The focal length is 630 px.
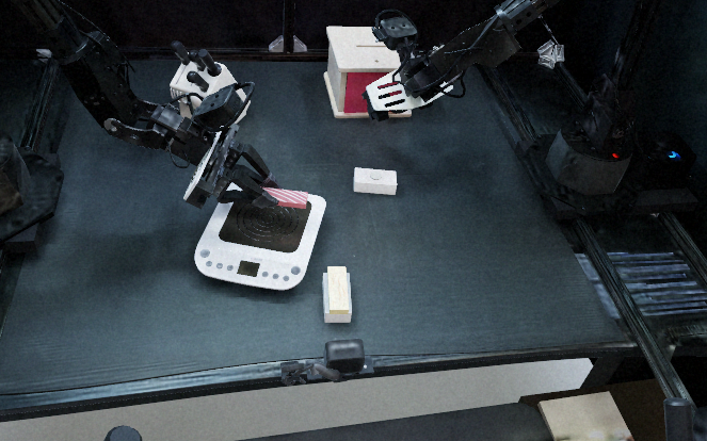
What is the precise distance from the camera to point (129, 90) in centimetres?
83.0

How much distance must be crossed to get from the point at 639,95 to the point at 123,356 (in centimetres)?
101.2

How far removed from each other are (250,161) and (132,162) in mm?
261

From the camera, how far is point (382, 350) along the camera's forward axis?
0.830 meters

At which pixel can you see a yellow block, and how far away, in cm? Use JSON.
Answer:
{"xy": [337, 288], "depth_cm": 85.8}

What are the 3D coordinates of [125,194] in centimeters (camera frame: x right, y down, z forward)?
(-34.7, -4.0, 99.6)

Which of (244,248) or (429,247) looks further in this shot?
(429,247)

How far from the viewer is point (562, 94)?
1.337 metres

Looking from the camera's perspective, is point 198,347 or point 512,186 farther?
point 512,186

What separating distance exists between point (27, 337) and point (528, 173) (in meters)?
0.777

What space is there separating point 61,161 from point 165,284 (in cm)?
31.6

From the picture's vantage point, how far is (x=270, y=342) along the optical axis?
82.6 centimetres

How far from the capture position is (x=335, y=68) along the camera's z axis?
118.3 cm

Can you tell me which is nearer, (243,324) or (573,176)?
(243,324)

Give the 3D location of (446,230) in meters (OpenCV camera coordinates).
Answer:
(0.148, 0.016, 1.002)

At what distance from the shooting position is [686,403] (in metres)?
0.565

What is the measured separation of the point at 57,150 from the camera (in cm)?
105.4

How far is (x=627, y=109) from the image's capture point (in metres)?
0.939
